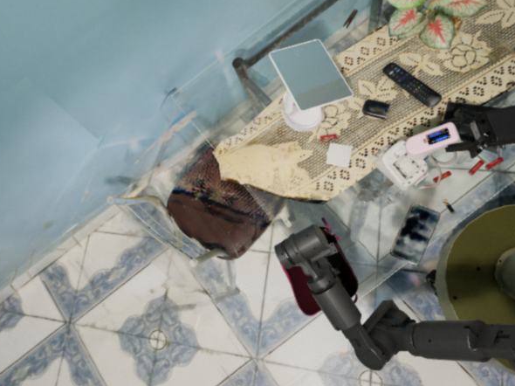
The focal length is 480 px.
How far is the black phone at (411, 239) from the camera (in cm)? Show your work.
Actual size: about 16.9 cm
Endpoints: (402, 261), (427, 207)
Size in pixels = sqrt((427 - 402)^2 + (261 - 207)^2) = 60 px
Depth = focal length * actual size / size in pixels = 480 * 16.9 / 60 = 135.2 cm
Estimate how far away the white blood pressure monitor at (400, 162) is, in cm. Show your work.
Actual size: about 12.1 cm
Endpoints: (387, 149), (417, 180)
Size in pixels = sqrt((417 - 387)^2 + (180 - 149)^2) = 43 px
Depth = focal length * actual size / size in pixels = 480 * 12.1 / 43 = 135.1 cm
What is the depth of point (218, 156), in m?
1.55
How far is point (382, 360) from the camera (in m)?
0.99
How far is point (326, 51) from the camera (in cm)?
138.6
